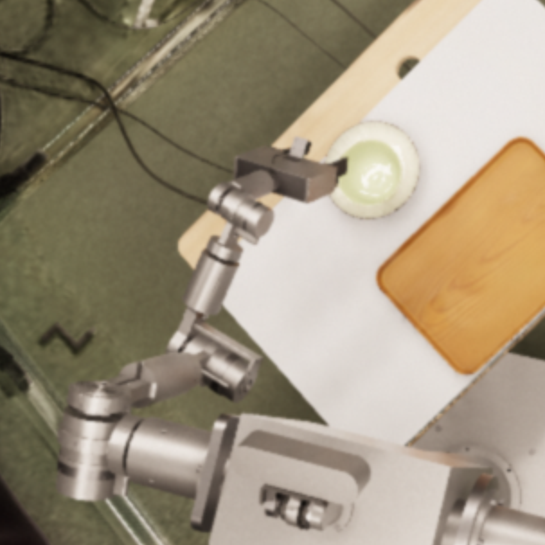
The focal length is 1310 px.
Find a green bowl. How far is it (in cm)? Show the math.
Position in the image: (371, 173)
Endpoints: (370, 138), (370, 206)
Size in pixels = 206 - 138 = 68 px
Real size ~ 12.2 cm
Distance from the camera = focal length * real size / size in pixels = 1310 * 12.2 / 68 = 235.0 cm
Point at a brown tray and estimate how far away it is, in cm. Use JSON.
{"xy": [515, 218], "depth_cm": 231.7}
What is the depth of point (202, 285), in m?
2.05
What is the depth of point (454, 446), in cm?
252.8
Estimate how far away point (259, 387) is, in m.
3.09
